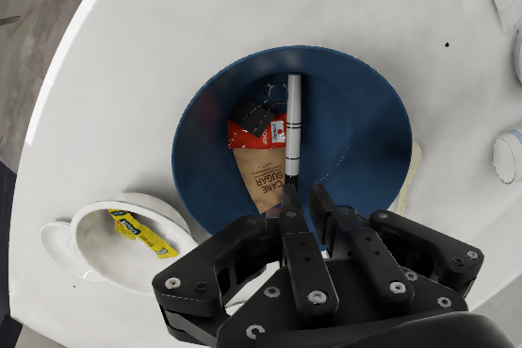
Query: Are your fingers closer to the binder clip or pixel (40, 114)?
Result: That would be the binder clip.
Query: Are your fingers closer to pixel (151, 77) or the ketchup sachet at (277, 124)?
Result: That would be the ketchup sachet at (277, 124).
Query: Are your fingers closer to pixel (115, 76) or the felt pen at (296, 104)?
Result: That would be the felt pen at (296, 104).
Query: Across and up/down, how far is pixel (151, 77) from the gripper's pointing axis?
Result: Move the gripper 11.6 cm to the left and 7.8 cm up.
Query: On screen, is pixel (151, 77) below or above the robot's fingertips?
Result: Pixel (151, 77) appears above the robot's fingertips in the photo.
